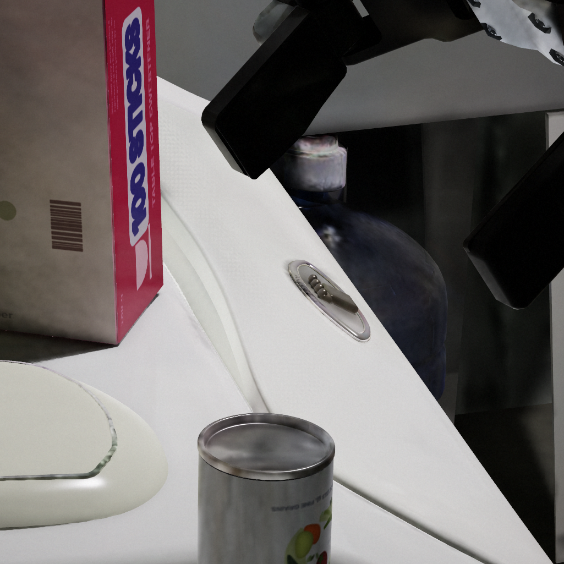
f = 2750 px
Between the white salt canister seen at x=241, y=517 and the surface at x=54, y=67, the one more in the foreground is the white salt canister seen at x=241, y=517.
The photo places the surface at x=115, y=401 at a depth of 103.5 cm.
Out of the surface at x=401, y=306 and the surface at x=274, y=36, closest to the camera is the surface at x=274, y=36.
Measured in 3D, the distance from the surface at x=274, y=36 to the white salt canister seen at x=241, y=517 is 20.1 cm.
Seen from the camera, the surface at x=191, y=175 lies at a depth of 138.8 cm.
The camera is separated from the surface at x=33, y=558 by 93.2 cm.
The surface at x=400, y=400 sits 120.0 cm from the camera.
